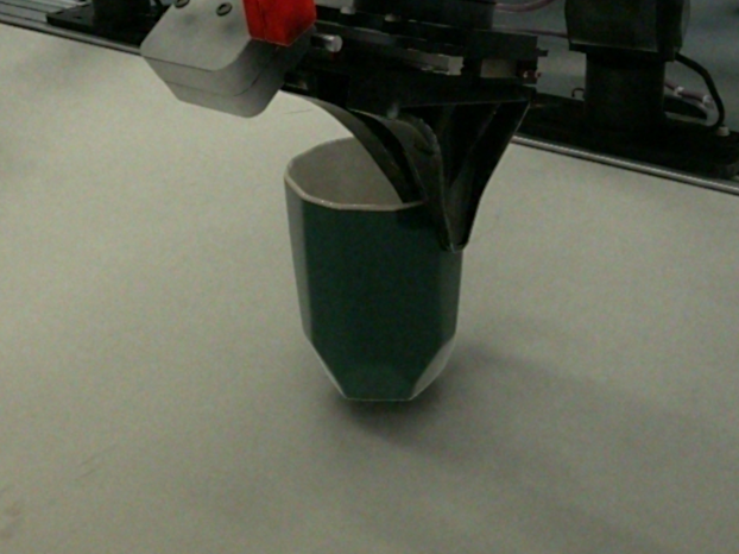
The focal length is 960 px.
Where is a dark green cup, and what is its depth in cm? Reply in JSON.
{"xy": [380, 325], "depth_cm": 43.0}
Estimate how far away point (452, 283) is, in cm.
44.4
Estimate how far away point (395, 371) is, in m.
0.443
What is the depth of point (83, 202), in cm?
68.9
